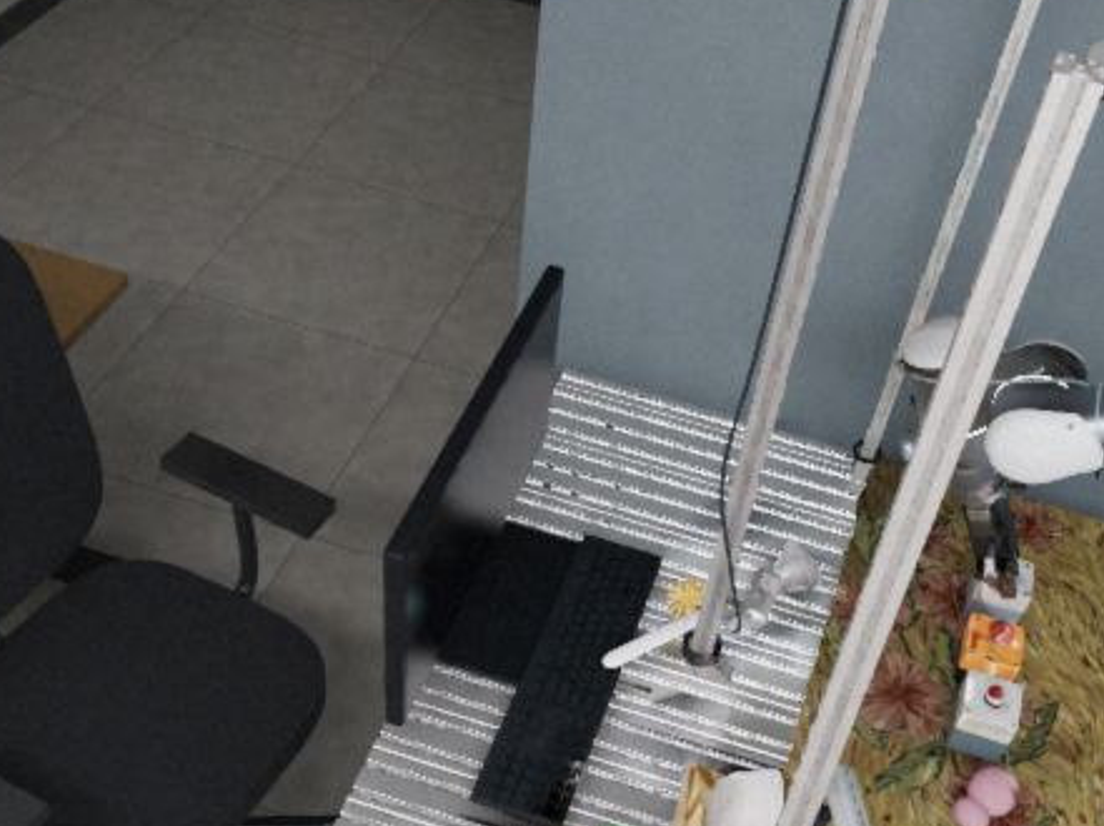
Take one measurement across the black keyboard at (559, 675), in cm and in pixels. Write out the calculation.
Real size: about 11.5 cm
Endpoints: (528, 664), (610, 695)
Apparent size = sqrt((610 - 528)^2 + (695 - 664)^2) = 88 px
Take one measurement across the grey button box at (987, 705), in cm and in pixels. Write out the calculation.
Real size: about 10.8 cm
Endpoints: (971, 755), (997, 678)
Apparent size = sqrt((997 - 971)^2 + (755 - 678)^2) = 81 px
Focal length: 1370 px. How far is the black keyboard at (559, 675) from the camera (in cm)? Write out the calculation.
Distance = focal length * real size / apparent size = 1370 * 11.5 / 88 = 179.0 cm
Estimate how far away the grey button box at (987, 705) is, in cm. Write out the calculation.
Distance = focal length * real size / apparent size = 1370 * 10.8 / 81 = 182.7 cm
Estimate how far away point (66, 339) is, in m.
2.128
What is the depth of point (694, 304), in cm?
210.0
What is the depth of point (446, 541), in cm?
158.7
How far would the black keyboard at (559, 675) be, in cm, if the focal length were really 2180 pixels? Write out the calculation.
Distance = focal length * real size / apparent size = 2180 * 11.5 / 88 = 284.9 cm
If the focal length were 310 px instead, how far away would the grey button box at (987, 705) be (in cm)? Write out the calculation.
Distance = focal length * real size / apparent size = 310 * 10.8 / 81 = 41.3 cm
